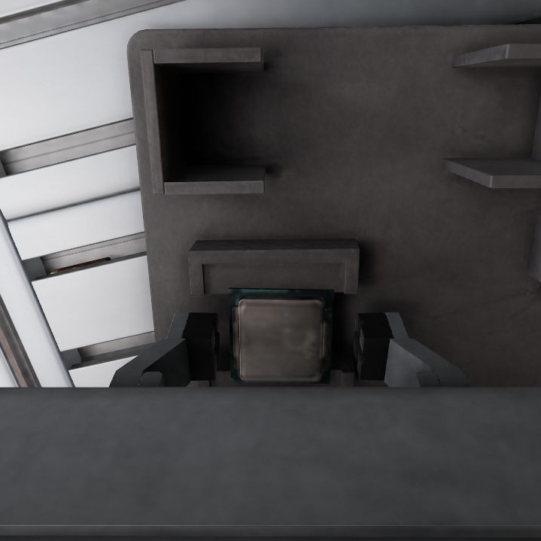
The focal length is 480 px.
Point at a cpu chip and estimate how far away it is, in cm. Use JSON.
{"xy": [271, 339], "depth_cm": 17.0}
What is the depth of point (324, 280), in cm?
16.8
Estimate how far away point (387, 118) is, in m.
0.16
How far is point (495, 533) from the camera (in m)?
0.09
